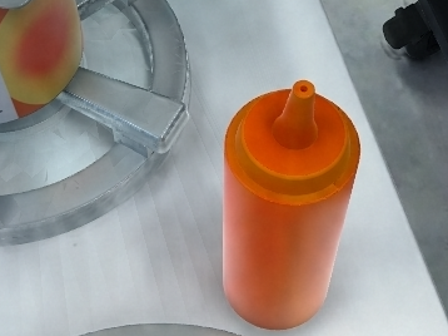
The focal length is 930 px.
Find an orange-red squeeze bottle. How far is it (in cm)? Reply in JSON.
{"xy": [285, 230], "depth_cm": 23.9}
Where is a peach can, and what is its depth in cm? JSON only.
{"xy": [41, 45], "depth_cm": 29.0}
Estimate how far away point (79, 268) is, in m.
0.308
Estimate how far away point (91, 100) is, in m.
0.314
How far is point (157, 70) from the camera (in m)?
0.339
